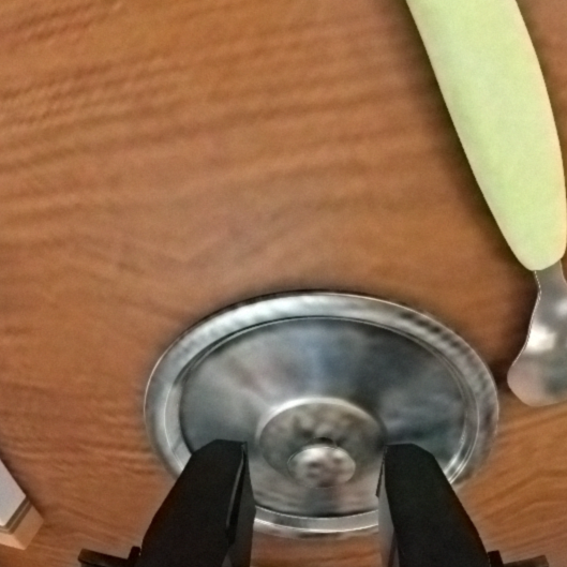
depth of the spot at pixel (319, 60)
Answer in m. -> 0.093 m.
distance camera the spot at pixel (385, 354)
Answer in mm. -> 121 mm.
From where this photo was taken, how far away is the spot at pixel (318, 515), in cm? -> 15.4 cm.
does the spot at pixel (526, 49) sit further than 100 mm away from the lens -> No.
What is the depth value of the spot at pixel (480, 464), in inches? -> 5.3 in.
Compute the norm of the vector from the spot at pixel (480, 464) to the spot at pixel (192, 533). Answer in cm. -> 8.7 cm.
